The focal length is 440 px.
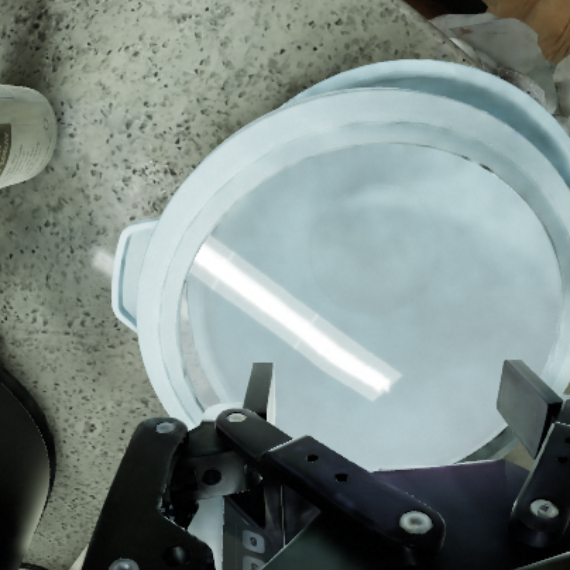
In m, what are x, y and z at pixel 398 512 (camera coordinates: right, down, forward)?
(0.020, 0.040, 0.068)

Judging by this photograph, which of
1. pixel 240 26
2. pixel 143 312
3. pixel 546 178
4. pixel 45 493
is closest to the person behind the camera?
pixel 546 178

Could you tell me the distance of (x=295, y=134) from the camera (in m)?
0.127

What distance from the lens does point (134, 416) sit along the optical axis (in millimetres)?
271

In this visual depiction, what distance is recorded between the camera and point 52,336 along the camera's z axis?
247 millimetres

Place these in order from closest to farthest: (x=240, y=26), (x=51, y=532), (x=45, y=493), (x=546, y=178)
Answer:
(x=546, y=178)
(x=240, y=26)
(x=45, y=493)
(x=51, y=532)

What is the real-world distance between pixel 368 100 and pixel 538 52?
84.3 cm

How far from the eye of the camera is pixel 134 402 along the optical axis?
26.7 cm

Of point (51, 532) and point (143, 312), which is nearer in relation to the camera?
point (143, 312)

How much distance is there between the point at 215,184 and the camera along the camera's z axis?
0.135 m

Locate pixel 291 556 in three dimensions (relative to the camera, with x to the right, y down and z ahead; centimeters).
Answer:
(0.1, 4.8, 6.8)

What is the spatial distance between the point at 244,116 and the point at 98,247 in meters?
0.107

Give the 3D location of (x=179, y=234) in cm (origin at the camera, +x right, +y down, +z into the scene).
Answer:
(-3.5, -1.7, 14.2)

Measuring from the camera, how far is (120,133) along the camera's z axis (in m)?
0.211

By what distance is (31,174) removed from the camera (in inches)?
7.89

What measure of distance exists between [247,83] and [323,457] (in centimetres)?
18.5

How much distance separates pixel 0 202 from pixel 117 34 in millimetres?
114

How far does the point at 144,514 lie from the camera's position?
0.074 metres

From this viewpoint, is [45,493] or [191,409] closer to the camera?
[191,409]

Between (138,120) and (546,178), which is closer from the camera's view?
(546,178)

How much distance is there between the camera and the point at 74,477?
0.945 ft

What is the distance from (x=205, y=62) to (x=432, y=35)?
120mm

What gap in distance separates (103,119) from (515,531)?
0.781 ft
